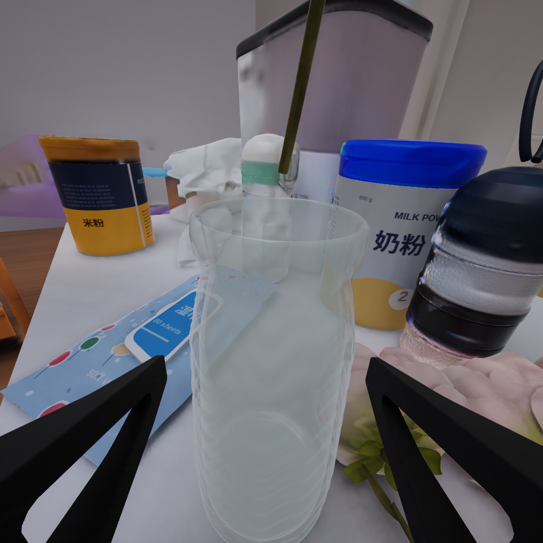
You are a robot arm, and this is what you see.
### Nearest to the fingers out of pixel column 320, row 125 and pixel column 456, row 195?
pixel column 456, row 195

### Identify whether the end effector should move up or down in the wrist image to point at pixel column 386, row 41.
up

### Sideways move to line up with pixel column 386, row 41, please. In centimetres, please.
13.1 right

